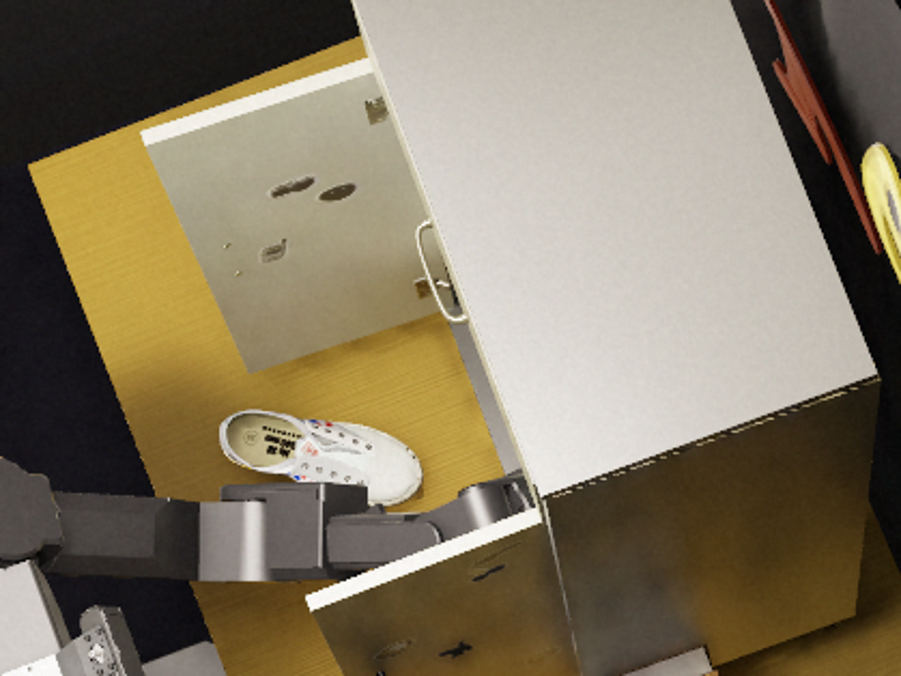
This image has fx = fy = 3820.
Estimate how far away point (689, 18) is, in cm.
351.1
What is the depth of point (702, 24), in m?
3.510
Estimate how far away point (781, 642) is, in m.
4.485
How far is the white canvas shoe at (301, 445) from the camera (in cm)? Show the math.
Actual span ≈ 25.0 cm
Edge pixels: (221, 422), (423, 481)
Span in pixels = √((423 - 221)² + (481 - 422)²) = 210 px
Depth = focal length · actual span / span in pixels = 3820 · 25.0 / 210 = 454.8 cm
